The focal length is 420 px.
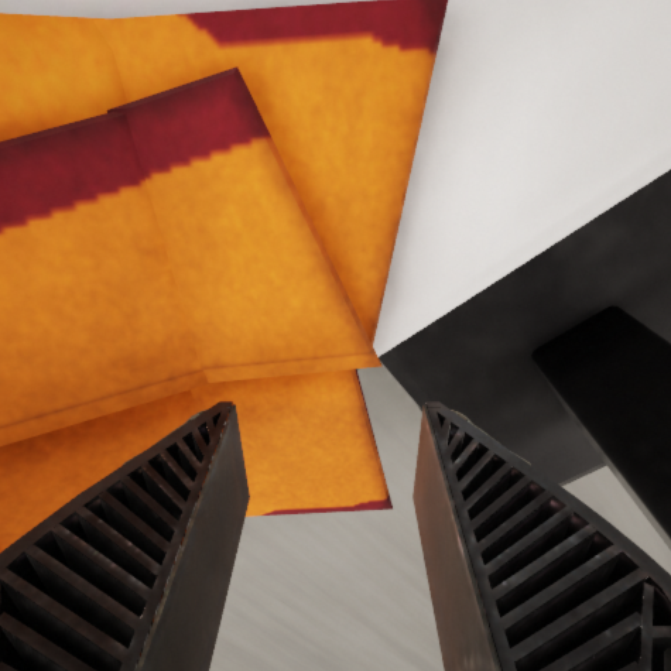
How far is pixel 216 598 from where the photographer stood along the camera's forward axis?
6.7cm

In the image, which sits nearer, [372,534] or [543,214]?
[543,214]

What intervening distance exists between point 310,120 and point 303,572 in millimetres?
1592

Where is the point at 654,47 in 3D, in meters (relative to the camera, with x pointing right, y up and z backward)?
(0.075, 0.068, -0.098)

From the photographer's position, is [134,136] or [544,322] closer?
[134,136]

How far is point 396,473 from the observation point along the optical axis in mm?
1204

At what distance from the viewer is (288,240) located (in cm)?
10.3

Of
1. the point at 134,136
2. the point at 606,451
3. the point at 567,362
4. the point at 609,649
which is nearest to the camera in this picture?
the point at 609,649

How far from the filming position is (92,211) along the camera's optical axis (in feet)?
0.307

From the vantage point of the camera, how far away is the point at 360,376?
1.046 meters

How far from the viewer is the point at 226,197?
98 mm

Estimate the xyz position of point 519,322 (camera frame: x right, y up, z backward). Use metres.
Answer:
(0.293, 0.020, -0.664)

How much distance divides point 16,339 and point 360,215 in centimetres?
8.4

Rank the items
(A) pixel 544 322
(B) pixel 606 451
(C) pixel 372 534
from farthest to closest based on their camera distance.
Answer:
(C) pixel 372 534 → (A) pixel 544 322 → (B) pixel 606 451

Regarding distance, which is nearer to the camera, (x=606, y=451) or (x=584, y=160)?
(x=584, y=160)

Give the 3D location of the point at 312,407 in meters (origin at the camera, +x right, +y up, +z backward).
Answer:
(-0.007, -0.024, -0.139)

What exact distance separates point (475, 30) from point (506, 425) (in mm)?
756

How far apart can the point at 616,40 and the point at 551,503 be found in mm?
106

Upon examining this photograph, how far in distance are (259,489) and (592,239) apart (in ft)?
2.054

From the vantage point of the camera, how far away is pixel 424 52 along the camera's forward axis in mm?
91

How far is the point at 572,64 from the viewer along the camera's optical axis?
0.100 meters

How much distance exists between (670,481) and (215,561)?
51.1 cm

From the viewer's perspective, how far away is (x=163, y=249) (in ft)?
0.337
